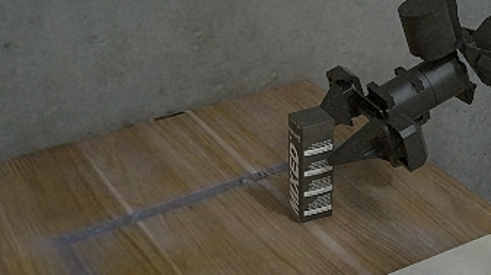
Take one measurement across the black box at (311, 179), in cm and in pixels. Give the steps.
Real span: about 14.0 cm
Edges: (311, 107), (311, 220)
Span in pixels = 220 - 107 = 113 px
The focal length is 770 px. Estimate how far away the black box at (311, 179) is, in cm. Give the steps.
Distance = focal length * real span / span in pixels = 770 * 14.0 / 113 = 95.4 cm
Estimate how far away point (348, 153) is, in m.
0.88
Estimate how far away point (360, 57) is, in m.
1.33
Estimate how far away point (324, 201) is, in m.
0.93
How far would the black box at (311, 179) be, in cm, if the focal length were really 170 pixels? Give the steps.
Distance = focal length * real span / span in pixels = 170 * 14.0 / 113 = 21.1 cm
